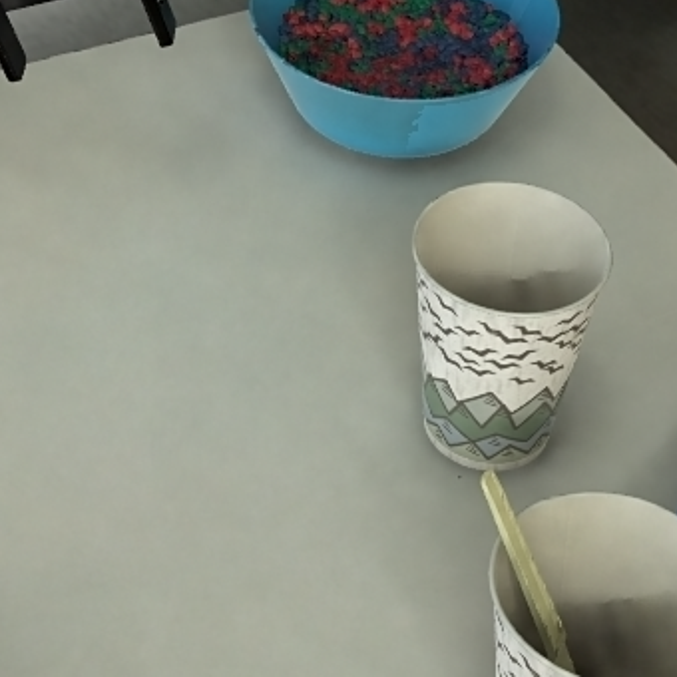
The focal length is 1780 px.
Q: The pale yellow utensil at (542, 618) from the paper cup at (518, 261), distance?
A. 0.087 m
B. 0.135 m
C. 0.210 m
D. 0.056 m
A: C. 0.210 m
Q: Longest side of the paper cup at (518, 261) — how long?
A. 0.132 m
B. 0.029 m
C. 0.281 m
D. 0.062 m
A: A. 0.132 m
Q: How wide is the paper cup at (518, 261), so I know how far to open the claw?
A. 0.052 m
B. 0.075 m
A: B. 0.075 m
